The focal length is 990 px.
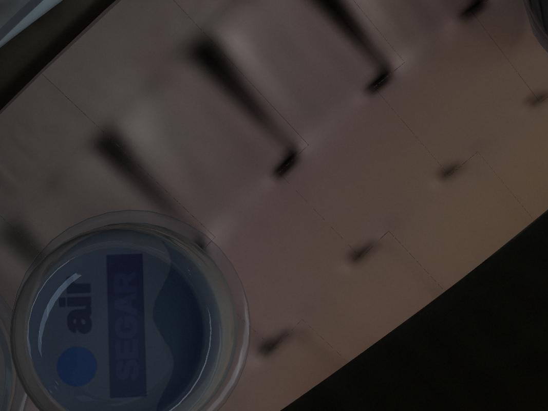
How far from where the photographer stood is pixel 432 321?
165 mm

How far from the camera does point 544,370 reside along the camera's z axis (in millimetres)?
137

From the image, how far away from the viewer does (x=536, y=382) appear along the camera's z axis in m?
0.135

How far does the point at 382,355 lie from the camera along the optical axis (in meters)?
0.164

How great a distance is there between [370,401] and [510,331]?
0.079 feet

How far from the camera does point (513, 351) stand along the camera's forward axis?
144 millimetres

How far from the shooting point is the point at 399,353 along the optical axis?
6.37 inches

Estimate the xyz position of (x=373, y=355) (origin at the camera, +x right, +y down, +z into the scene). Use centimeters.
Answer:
(1.7, 2.5, 16.6)

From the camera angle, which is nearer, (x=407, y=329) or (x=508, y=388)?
(x=508, y=388)

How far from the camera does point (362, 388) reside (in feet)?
0.521

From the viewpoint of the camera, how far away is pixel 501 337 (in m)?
0.149

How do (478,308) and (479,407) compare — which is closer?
(479,407)

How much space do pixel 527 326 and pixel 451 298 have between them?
0.021m

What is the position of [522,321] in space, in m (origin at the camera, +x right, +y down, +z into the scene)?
(0.038, 0.018, 0.150)

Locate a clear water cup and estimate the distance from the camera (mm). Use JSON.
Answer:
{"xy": [165, 282], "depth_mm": 230}

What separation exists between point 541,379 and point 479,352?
15 millimetres
